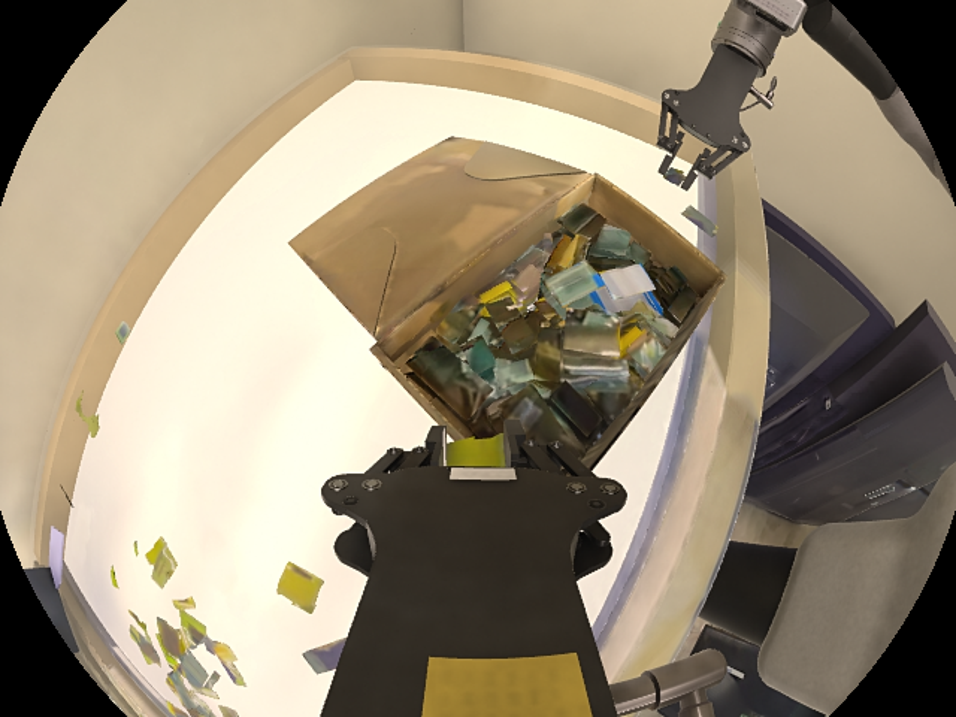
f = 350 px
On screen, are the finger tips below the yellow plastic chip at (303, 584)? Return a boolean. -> False.
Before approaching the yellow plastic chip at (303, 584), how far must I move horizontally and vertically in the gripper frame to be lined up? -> Aligning the claw with the yellow plastic chip at (303, 584) in the gripper's own frame takes 141 millimetres to the left and 154 millimetres down.
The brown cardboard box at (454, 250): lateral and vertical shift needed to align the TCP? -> Translate 15 millimetres to the left and 99 millimetres up.
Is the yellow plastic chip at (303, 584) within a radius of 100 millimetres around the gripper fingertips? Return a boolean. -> false
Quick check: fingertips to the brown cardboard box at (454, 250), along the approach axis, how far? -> 91 millimetres more.
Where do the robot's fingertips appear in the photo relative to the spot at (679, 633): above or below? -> In the photo, the robot's fingertips are above the spot at (679, 633).
